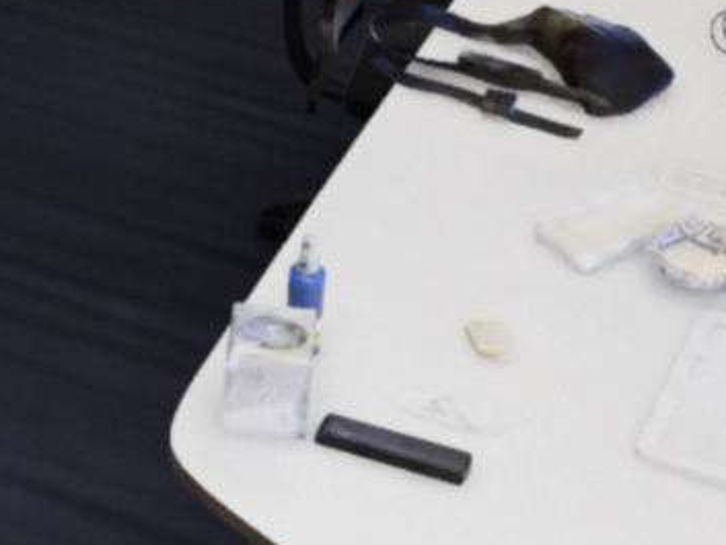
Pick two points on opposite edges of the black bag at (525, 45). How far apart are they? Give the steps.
Real size ≈ 49.0 cm
Endpoints: (397, 6), (666, 88)
Apparent size = √((666 - 397)² + (88 - 6)²) = 281 px
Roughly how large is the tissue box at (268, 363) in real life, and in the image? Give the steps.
Real size ≈ 17.0 cm
Endpoints: (262, 435), (274, 306)
Apparent size = √((274 - 262)² + (435 - 306)²) = 130 px
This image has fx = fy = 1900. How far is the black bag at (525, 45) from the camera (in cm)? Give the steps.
Distance from the camera = focal length × real size / apparent size = 1900 × 49.0 / 281 = 331.3 cm
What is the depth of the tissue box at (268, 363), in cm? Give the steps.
Distance from the camera = focal length × real size / apparent size = 1900 × 17.0 / 130 = 248.5 cm
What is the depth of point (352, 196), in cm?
290.6
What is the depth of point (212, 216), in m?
4.135
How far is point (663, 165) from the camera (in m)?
2.960
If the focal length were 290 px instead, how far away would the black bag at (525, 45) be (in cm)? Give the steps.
Distance from the camera = focal length × real size / apparent size = 290 × 49.0 / 281 = 50.6 cm
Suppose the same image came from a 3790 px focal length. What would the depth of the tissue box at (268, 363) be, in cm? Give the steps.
Distance from the camera = focal length × real size / apparent size = 3790 × 17.0 / 130 = 495.6 cm
